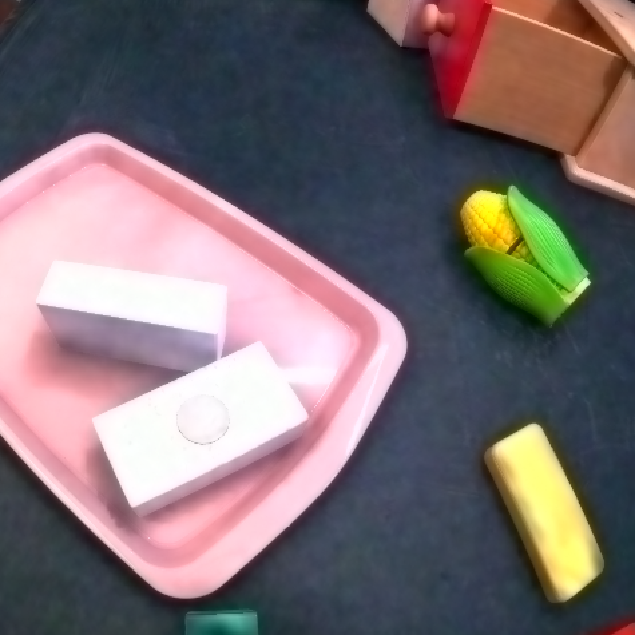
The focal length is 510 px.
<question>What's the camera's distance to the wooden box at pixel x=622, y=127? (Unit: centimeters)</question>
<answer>Around 29.2 cm.</answer>
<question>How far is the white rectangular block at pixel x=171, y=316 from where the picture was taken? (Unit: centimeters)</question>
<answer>I'd estimate 17.4 cm.</answer>
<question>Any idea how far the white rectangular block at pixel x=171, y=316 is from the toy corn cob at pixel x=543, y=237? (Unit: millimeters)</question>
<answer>Around 172 mm, point to point.</answer>
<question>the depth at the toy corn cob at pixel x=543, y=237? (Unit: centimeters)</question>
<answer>Somewhere near 22.5 cm.</answer>
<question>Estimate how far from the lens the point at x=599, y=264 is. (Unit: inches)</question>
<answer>The point at x=599, y=264 sits about 11.5 in away.</answer>
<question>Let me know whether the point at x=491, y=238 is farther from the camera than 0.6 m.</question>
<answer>No.</answer>
